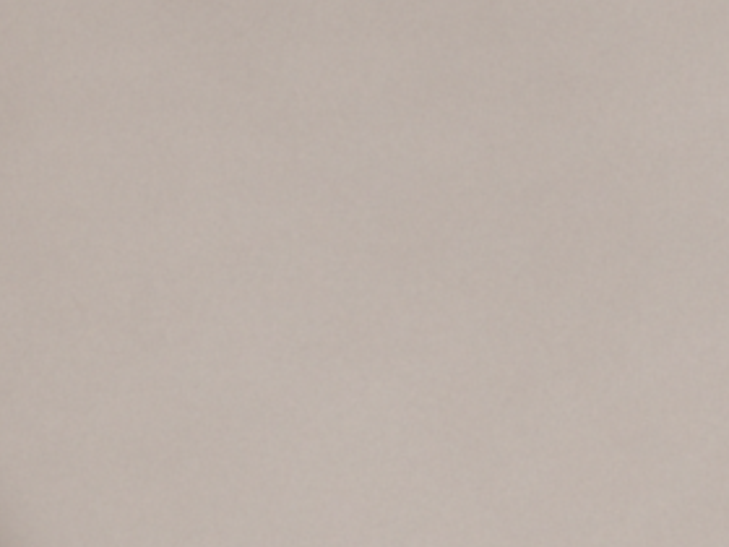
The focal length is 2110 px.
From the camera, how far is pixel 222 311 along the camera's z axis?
370 millimetres

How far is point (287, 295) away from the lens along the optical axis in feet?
1.215

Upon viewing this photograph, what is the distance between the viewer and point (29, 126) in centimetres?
36.7

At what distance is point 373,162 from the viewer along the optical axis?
36.8cm

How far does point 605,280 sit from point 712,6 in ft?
0.169

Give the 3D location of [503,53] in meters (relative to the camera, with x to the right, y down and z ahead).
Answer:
(0.024, -0.038, 0.367)

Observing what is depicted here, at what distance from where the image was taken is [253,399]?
0.372 metres

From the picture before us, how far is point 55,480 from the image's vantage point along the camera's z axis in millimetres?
373

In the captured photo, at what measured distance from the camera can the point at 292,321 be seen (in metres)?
0.371

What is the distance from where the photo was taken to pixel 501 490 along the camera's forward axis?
374mm

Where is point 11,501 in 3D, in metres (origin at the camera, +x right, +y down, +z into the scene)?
(-0.062, 0.040, 0.373)

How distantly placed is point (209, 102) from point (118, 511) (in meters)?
0.074

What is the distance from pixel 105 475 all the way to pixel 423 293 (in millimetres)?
64

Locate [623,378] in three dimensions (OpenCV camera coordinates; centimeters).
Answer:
(4.6, 1.9, 37.3)

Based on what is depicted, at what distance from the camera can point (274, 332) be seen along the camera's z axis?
37.1 cm

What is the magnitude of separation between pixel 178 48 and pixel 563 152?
69 millimetres
